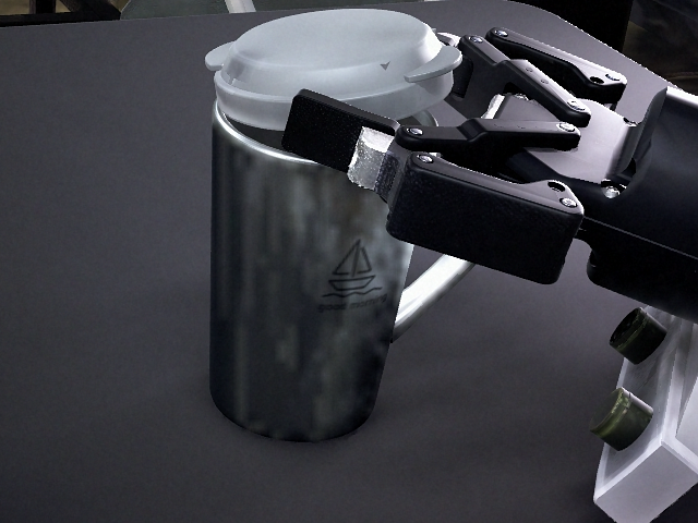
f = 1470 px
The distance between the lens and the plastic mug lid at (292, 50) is 52 cm.
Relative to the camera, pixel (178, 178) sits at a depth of 77 cm.
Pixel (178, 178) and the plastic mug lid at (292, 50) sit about 26 cm from each other.
